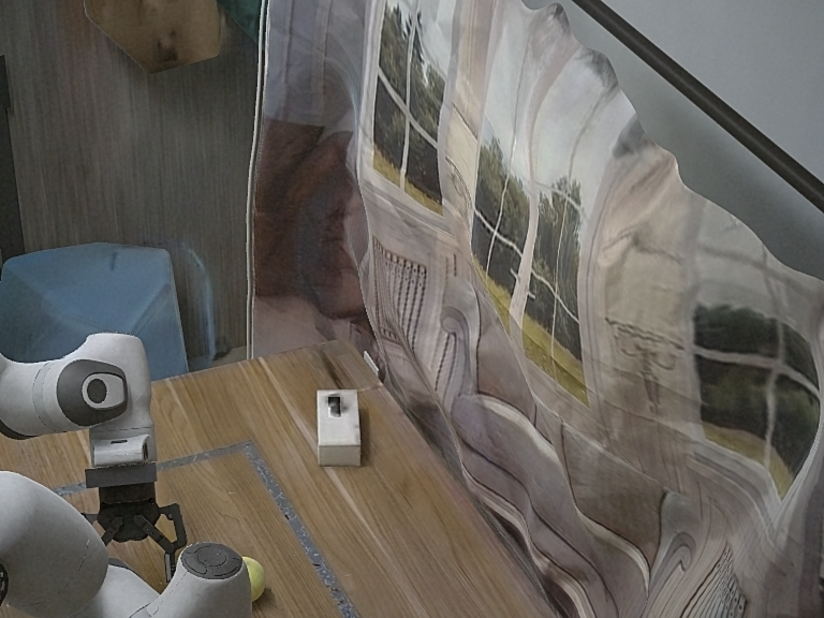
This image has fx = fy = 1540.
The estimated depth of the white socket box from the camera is 2.47 m.
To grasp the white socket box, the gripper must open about 0.07 m.
